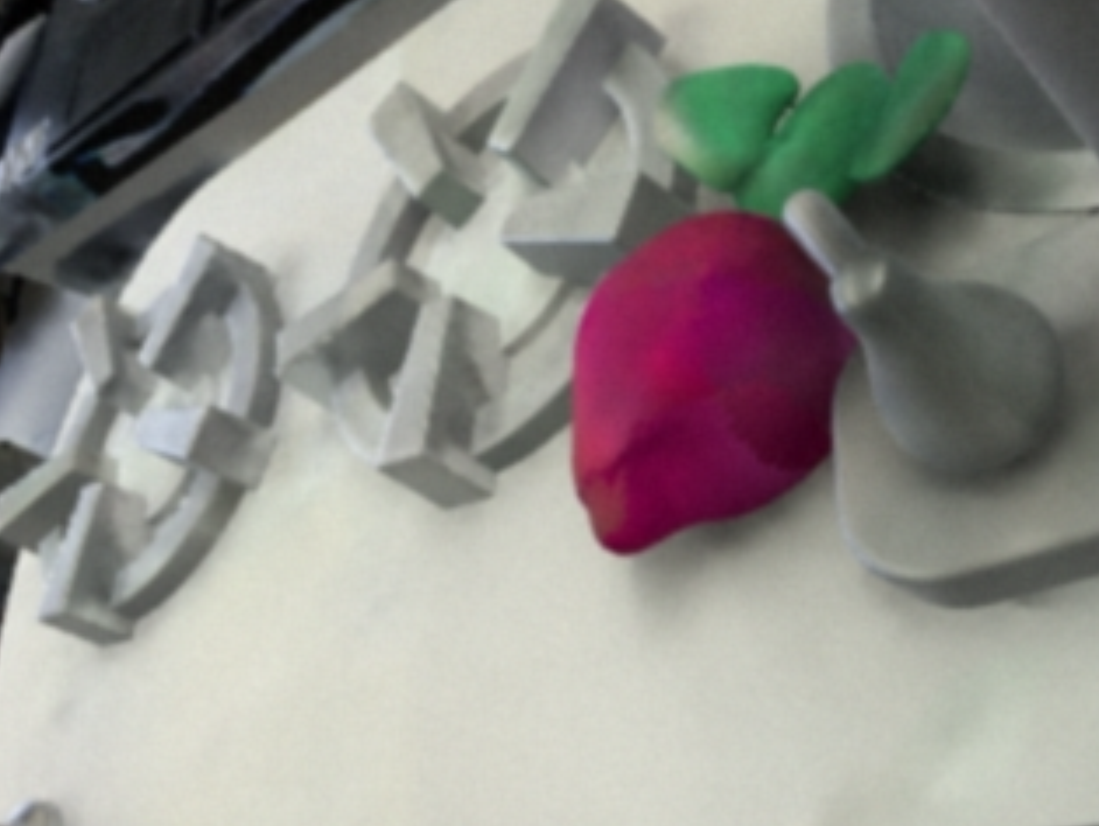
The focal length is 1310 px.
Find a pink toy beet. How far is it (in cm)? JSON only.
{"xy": [652, 425], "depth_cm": 24.4}
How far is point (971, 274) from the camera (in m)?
0.232
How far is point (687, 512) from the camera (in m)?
0.255
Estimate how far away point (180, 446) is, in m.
0.396
